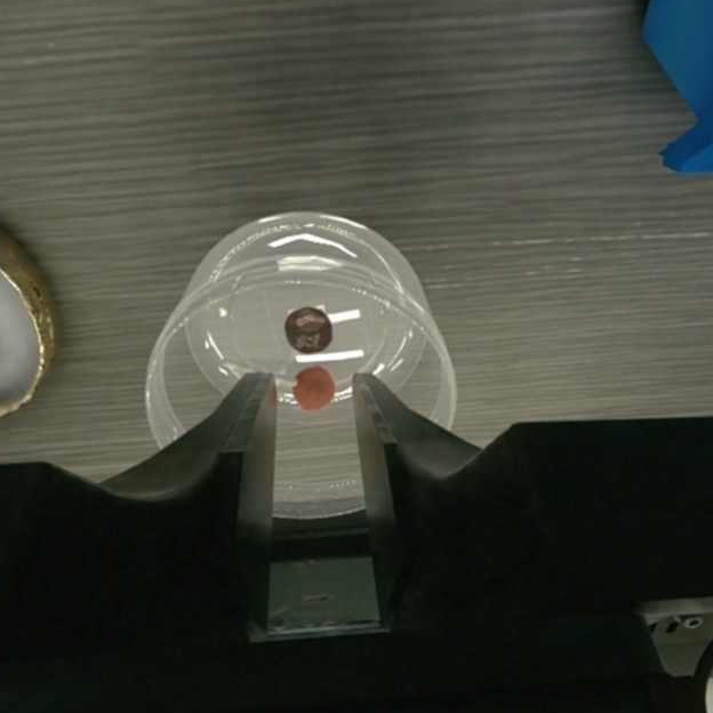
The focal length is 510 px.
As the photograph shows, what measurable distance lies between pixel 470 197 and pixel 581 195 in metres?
0.035

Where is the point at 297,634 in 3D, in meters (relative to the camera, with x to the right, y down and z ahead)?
(-0.032, 0.152, 0.279)

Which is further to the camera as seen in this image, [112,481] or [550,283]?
[550,283]

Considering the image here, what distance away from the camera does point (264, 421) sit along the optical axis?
4.75 inches

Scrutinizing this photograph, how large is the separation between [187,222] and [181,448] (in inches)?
3.58

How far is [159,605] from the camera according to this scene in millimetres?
56

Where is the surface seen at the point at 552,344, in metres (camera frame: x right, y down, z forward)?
(0.073, -0.004, 0.190)

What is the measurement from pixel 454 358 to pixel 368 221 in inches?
2.46

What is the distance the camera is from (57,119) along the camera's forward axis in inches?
5.50

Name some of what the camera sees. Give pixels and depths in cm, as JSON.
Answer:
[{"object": "pink lollipop", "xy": [309, 383], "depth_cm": 17.3}, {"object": "dark lollipop", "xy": [303, 328], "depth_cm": 15.9}]

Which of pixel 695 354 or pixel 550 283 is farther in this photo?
pixel 695 354

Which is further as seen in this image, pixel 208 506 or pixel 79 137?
pixel 79 137

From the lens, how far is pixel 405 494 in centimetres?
8.4

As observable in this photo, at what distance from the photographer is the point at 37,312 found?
0.524 feet

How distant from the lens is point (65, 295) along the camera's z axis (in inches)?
6.64

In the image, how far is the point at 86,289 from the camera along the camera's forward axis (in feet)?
0.551

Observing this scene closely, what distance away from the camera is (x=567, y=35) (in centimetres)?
13.5

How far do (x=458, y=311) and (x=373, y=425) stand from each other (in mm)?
88
